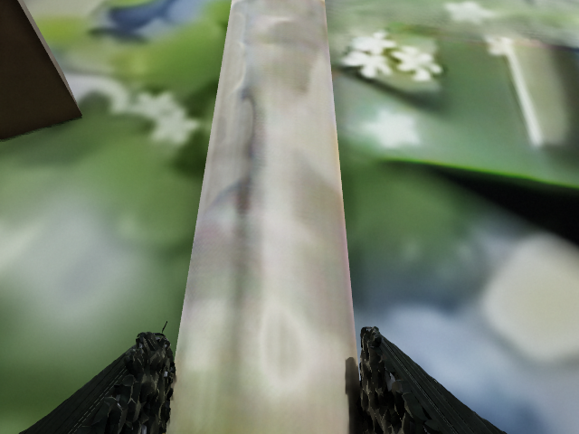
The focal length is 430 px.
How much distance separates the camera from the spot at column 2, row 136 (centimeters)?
It's 16.2 cm away.
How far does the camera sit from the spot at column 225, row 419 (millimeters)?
Roughly 93 mm from the viewpoint.
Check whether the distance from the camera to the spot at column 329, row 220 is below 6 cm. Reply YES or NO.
NO
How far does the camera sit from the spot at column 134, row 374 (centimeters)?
The depth is 7.5 cm.
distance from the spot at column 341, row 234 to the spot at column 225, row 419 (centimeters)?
5.9 cm
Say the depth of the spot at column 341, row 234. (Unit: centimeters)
Its depth is about 12.7 cm.
